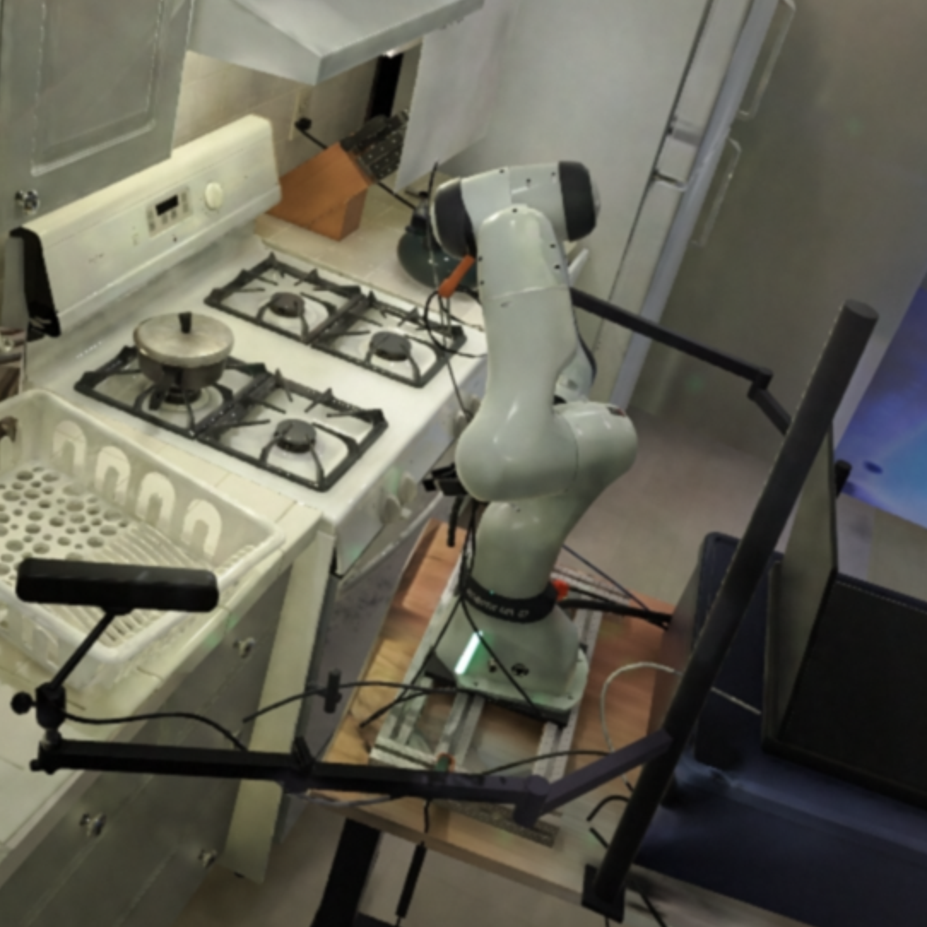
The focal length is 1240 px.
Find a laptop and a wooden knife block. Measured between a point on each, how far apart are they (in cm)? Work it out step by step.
Laptop: at (900, 705), depth ~ 154.3 cm
Wooden knife block: at (329, 190), depth ~ 260.9 cm
Offset in the image plane ~ 121.3 cm
Depth offset = 260.9 - 154.3 = 106.6 cm
Straight-line distance = sqrt(offset in the image plane**2 + depth offset**2) = sqrt(121.3**2 + 106.6**2) = 161.5 cm
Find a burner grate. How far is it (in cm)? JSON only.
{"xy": [329, 336], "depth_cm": 229.8}
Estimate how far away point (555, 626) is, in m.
1.644
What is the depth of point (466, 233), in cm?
156.2
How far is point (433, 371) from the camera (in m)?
2.307
